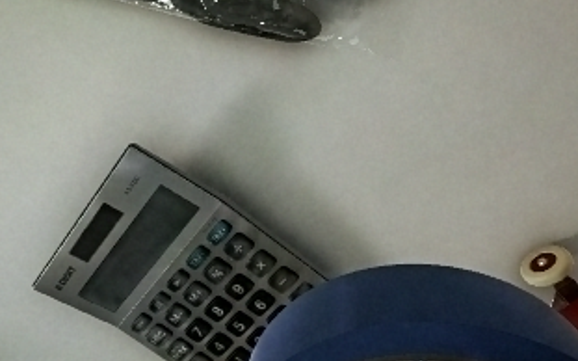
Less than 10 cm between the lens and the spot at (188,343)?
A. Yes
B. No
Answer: B
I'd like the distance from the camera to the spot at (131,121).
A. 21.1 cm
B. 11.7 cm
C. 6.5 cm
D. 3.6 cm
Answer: A
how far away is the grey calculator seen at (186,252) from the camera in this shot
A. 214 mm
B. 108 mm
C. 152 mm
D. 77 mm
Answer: A
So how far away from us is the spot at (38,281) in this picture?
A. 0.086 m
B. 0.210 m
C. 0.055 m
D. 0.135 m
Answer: B
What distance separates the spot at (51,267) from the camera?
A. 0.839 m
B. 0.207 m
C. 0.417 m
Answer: B
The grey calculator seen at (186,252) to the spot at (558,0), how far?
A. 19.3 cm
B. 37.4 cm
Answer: A
